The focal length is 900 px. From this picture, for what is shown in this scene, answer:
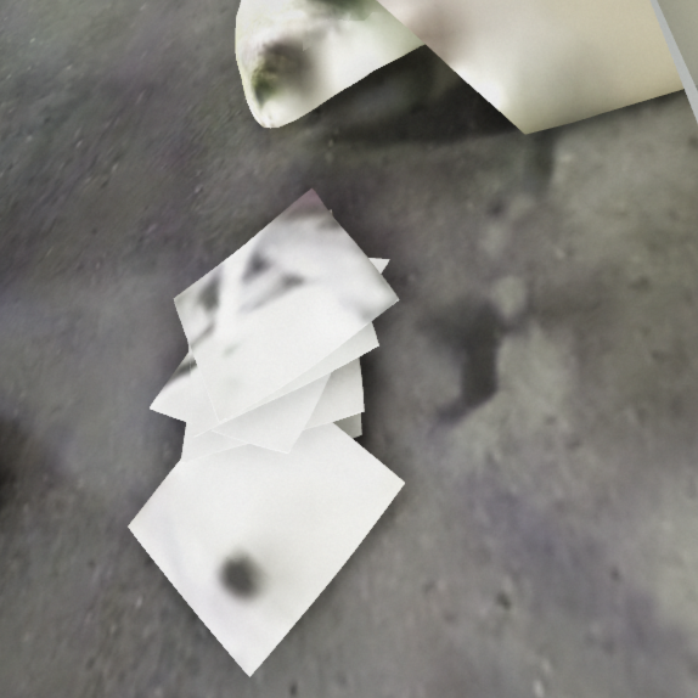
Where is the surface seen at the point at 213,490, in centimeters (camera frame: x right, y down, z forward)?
(-3.2, 3.4, 21.3)

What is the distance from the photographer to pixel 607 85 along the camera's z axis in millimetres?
221

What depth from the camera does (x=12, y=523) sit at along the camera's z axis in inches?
9.77

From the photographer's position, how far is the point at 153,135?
0.323 metres

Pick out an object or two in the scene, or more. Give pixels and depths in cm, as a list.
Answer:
- packet [251,304]: 22.3 cm

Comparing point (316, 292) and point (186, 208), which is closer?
point (316, 292)

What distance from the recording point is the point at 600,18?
207 millimetres

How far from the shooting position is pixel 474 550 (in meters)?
0.182

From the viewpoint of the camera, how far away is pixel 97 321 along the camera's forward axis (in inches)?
11.01

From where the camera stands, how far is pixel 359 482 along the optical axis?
196mm

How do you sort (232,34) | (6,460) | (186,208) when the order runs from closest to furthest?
1. (6,460)
2. (186,208)
3. (232,34)

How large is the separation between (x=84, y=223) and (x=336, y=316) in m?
0.145

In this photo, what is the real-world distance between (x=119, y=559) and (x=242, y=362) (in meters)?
0.061

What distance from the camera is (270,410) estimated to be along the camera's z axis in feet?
0.691

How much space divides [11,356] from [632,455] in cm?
20.2

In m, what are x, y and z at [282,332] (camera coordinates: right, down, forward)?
(-0.016, -0.004, 0.211)

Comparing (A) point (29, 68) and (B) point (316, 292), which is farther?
(A) point (29, 68)

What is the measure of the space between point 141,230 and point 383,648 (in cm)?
17.0
